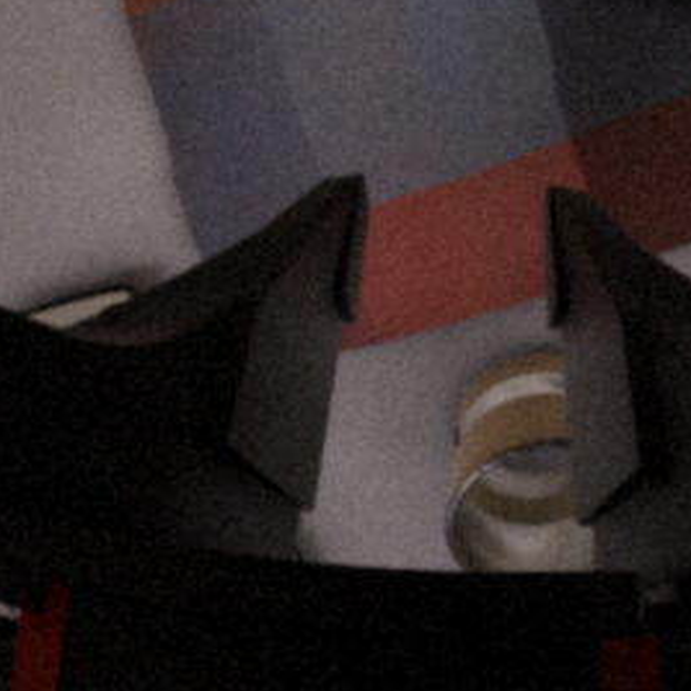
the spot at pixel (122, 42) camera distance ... 29 cm
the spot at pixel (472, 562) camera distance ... 28 cm
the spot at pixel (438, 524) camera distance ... 38 cm
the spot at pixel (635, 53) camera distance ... 26 cm
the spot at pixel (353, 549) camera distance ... 39 cm
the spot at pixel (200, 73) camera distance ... 28 cm
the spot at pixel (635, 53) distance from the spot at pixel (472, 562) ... 21 cm
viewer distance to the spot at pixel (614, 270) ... 10 cm
